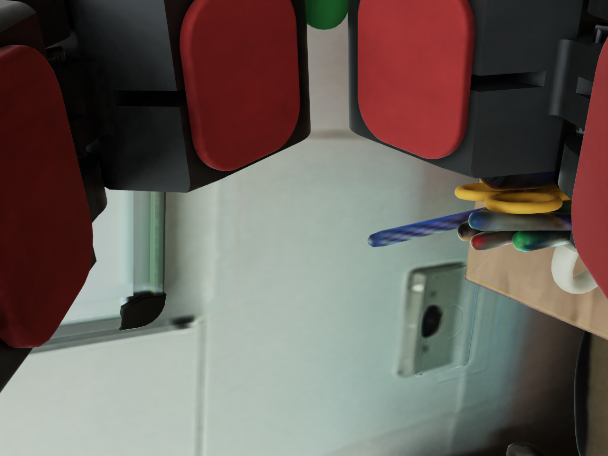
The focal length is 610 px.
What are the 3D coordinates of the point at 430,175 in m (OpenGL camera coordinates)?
(0.120, 0.049, -0.578)

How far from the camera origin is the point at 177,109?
0.11 metres

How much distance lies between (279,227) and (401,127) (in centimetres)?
37.9

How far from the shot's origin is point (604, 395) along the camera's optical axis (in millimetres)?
559

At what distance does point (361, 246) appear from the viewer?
1.819 feet

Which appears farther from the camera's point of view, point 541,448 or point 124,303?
point 541,448

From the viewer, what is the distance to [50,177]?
0.08m

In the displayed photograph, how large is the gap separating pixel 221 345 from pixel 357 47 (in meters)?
0.40

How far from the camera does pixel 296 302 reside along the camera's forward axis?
531mm

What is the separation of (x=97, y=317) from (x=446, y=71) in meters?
0.36

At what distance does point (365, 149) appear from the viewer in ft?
1.74

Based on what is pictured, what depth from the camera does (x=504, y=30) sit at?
0.11m

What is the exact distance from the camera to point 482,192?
0.30 m

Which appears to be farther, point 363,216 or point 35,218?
point 363,216

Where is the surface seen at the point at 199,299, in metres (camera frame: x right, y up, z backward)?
(-0.082, -0.057, -0.481)

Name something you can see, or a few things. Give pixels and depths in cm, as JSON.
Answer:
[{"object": "grey wall socket", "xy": [454, 295], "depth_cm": 62.8}, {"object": "blue patterned pen", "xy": [439, 226], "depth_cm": 30.0}]

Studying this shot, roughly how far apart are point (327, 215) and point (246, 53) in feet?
1.35

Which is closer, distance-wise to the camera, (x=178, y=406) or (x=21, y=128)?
(x=21, y=128)
